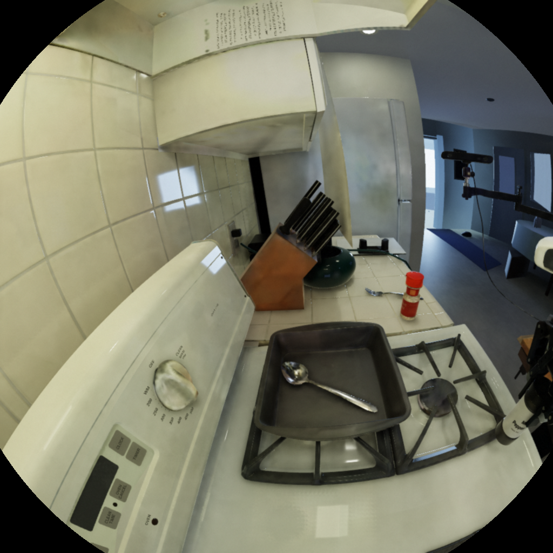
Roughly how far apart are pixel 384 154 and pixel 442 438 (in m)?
1.146

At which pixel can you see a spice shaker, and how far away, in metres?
[409,304], 0.469 metres

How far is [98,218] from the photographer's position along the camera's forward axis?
22.0 cm

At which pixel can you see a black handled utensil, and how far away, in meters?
[305,201], 0.487 meters

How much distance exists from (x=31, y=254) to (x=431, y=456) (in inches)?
22.01

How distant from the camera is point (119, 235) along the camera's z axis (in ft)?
0.854

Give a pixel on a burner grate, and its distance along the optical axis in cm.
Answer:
(382,458), 21.2 cm

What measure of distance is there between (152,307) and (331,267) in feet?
1.699

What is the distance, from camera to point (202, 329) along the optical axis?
0.910 feet

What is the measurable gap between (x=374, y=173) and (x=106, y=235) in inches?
44.31

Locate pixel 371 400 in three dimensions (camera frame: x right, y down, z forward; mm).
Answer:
(154, 202, 304)

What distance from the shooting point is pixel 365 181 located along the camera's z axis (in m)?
0.995

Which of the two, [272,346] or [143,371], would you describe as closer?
[143,371]

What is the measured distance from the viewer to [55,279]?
0.513 feet

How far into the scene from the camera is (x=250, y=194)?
102.9 cm

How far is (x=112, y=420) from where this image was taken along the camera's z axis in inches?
4.65

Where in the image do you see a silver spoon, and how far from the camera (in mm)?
(290, 369), 385 mm

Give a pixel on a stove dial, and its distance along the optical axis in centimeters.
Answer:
(175, 384), 18.6 centimeters

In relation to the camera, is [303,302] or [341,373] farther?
[303,302]

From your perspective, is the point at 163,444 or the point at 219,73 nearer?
the point at 163,444

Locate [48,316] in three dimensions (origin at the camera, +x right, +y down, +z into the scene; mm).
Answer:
(-235, 42, 143)

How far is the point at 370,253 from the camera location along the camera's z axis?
2.830 ft
